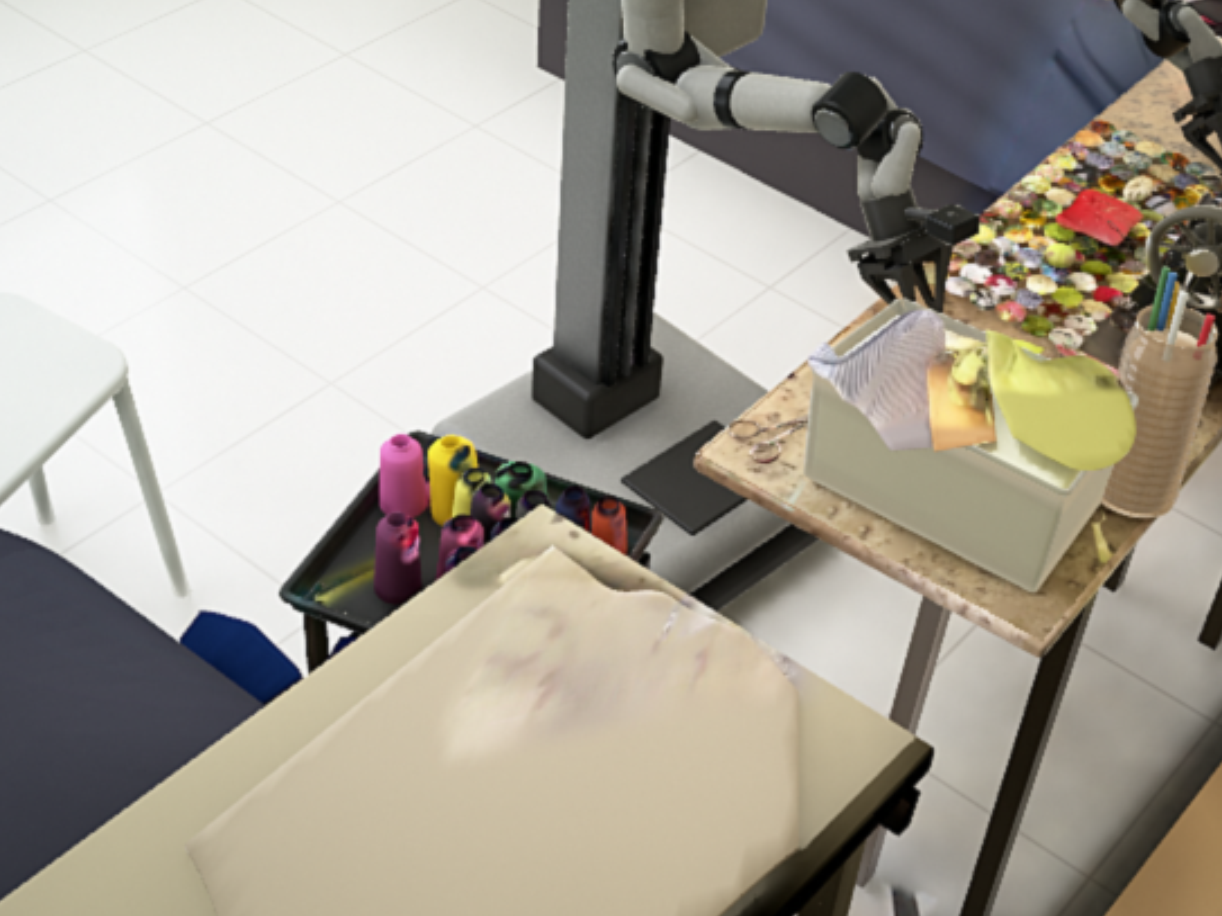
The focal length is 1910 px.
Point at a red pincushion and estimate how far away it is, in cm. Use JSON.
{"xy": [1094, 210], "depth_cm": 228.4}
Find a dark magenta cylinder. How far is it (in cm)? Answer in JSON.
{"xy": [403, 563], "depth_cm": 197.2}
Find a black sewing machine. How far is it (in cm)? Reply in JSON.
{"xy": [1220, 284], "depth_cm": 198.1}
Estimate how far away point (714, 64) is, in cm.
217.9
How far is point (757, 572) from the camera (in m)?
2.815
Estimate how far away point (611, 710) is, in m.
1.591
